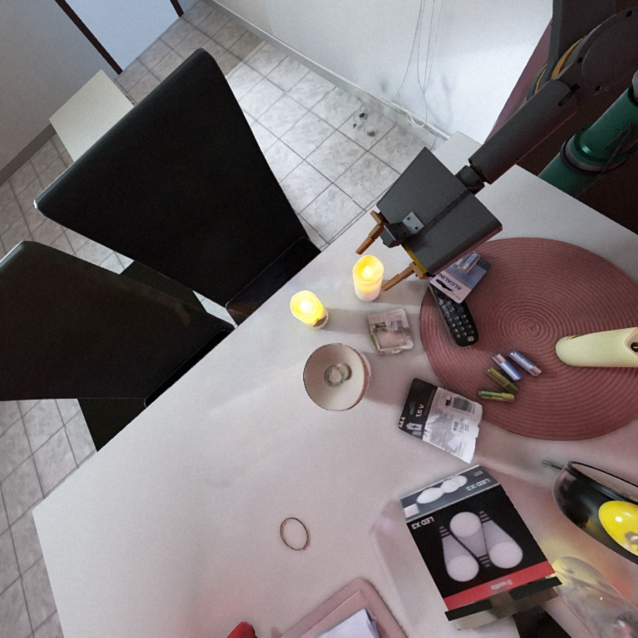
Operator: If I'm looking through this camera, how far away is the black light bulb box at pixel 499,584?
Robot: 29.0 cm
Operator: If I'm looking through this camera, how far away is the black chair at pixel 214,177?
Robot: 61.6 cm
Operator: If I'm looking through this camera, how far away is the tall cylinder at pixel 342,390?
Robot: 24.6 cm
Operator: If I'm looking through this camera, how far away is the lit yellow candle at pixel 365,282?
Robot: 36.6 cm
